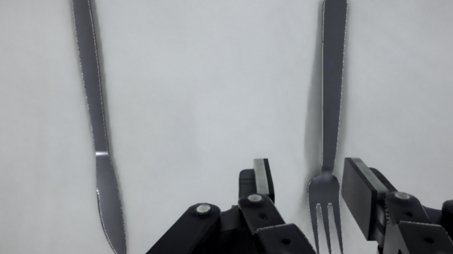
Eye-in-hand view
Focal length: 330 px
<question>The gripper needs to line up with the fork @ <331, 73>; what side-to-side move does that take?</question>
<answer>3.1cm right.</answer>
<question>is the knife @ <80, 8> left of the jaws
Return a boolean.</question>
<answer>True</answer>
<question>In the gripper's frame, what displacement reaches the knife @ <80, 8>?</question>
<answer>13.5cm left, 8.1cm up, 7.8cm forward.</answer>
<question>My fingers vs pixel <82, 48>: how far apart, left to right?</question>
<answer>13.7cm left.</answer>
